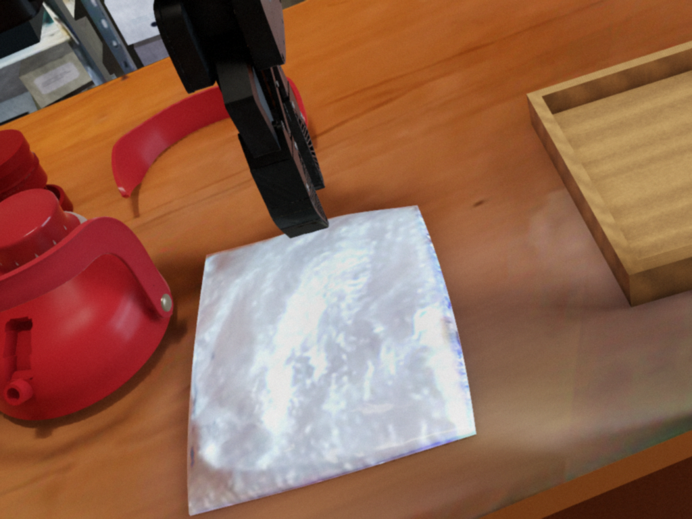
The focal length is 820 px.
The wooden tray seen at (x=620, y=76) — depth (centimeters)?
54.1
How far into the scene is the white rectangular sheet seen at (x=364, y=304), counting from the camera (centimeters)?
47.3
Could you work out the distance between the surface at (x=658, y=194) and the wooden tray seen at (x=620, y=76) (centimeters)?
10.7
Depth of the loose red carrying handle seen at (x=136, y=153) from the viewer (centimeters)?
65.8
How far does the camera sit from the red rounded container seen at (x=107, y=309) (centimeters)?
48.2
distance from the red rounded container seen at (x=107, y=309) to the white rectangular sheet seen at (x=364, y=304) (centimeters)?
15.1
